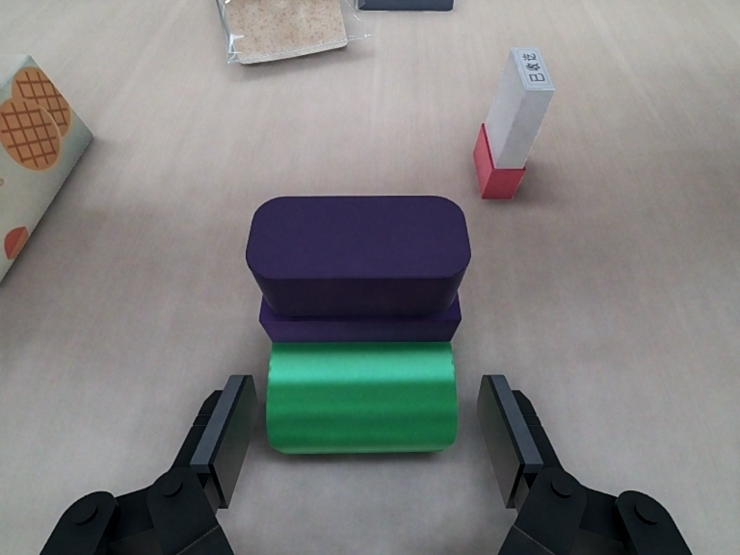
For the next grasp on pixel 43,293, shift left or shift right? left
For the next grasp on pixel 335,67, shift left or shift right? left
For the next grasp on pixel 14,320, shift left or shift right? left
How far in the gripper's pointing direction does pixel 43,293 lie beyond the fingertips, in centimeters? 4.7
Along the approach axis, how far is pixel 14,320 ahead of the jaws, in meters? 0.034
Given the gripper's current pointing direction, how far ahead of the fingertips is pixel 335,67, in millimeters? 214
